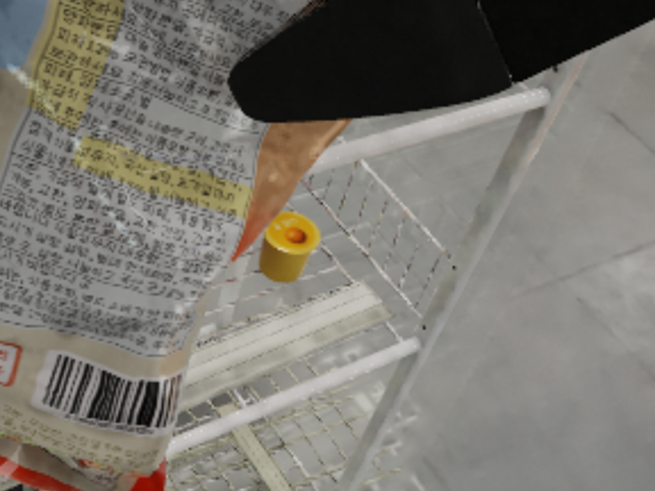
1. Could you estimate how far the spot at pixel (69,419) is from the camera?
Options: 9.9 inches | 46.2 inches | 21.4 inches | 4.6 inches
9.9 inches
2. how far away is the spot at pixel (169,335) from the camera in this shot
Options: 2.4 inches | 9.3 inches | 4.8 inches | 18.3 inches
9.3 inches
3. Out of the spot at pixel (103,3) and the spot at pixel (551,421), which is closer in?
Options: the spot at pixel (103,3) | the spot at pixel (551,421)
the spot at pixel (103,3)
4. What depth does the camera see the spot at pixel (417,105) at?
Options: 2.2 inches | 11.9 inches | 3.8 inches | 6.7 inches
6.7 inches
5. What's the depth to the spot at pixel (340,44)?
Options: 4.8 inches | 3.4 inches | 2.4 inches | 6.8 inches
6.8 inches
